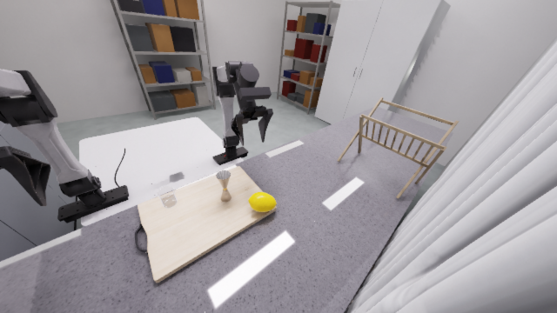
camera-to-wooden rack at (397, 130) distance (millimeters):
670
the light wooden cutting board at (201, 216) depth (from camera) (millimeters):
568
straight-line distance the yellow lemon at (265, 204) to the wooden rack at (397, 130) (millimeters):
571
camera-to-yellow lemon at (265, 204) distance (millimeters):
566
